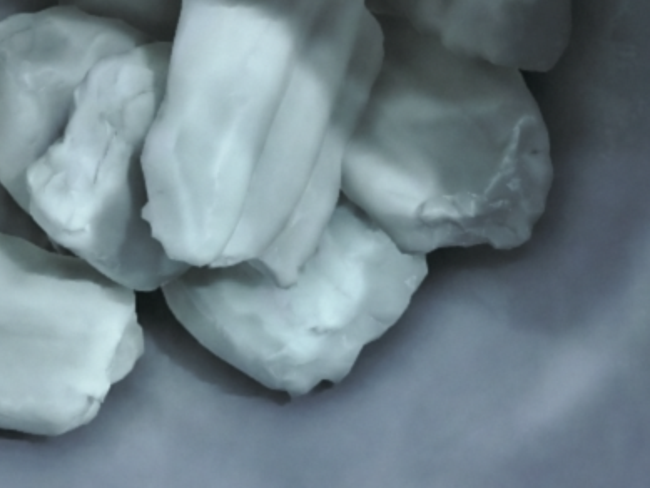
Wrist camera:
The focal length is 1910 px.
The point at [139, 112] is how far from the camera in cm? Digits only.
Answer: 16.9
How far from the camera would you say the point at [119, 219] is in cm? Digits only.
Answer: 17.3
Guess how far the point at [587, 204] is from the lens. Answer in cm. Digits only.
Answer: 17.4
distance from the point at [550, 370] to the point at [79, 336] in cm? Digits only.
Answer: 4.5
What's the depth of the point at [614, 42] in this frame in cm? Digits only.
Answer: 17.7
